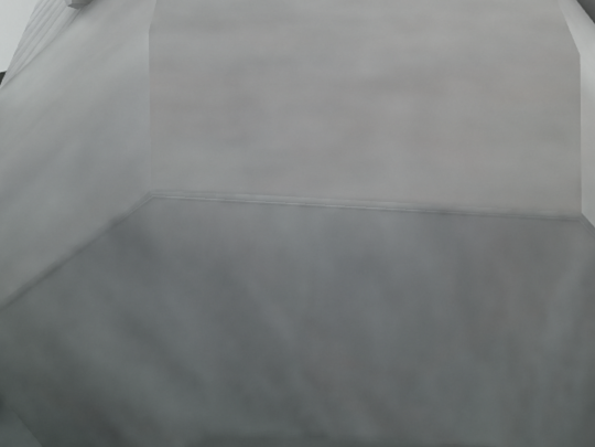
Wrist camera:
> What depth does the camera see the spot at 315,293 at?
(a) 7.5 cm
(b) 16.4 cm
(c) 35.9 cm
(a)
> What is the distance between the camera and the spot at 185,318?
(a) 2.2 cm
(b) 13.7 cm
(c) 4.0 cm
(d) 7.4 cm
(d)
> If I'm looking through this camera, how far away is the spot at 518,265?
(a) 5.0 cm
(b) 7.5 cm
(b)
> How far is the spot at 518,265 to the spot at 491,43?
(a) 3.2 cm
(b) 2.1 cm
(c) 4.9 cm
(b)
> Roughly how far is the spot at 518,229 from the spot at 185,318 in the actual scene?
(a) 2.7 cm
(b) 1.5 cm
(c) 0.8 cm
(a)
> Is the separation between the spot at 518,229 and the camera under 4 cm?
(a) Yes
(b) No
(b)
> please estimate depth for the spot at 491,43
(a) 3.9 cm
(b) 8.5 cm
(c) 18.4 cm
(b)
